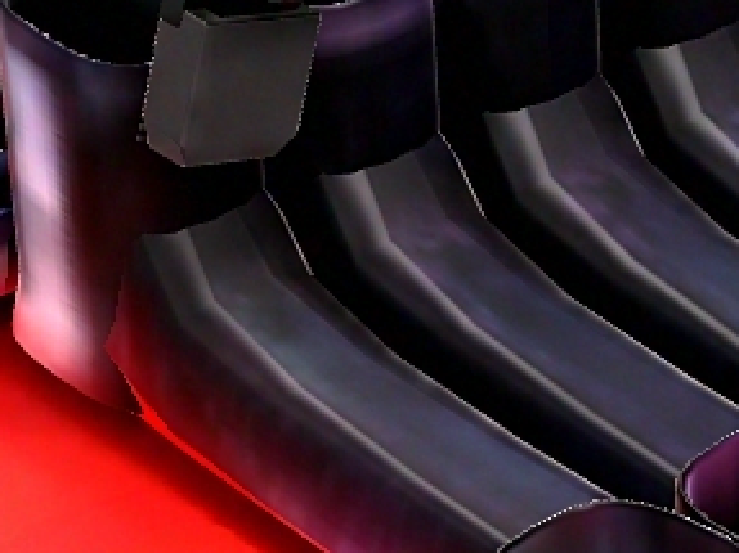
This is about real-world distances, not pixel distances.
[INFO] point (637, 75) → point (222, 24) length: 8.5 centimeters
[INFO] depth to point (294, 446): 67.5 centimeters
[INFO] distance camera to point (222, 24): 66.1 centimeters
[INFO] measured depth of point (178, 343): 68.8 centimeters
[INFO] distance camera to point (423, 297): 69.5 centimeters
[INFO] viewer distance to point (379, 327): 69.7 centimeters
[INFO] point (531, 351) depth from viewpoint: 68.5 centimeters
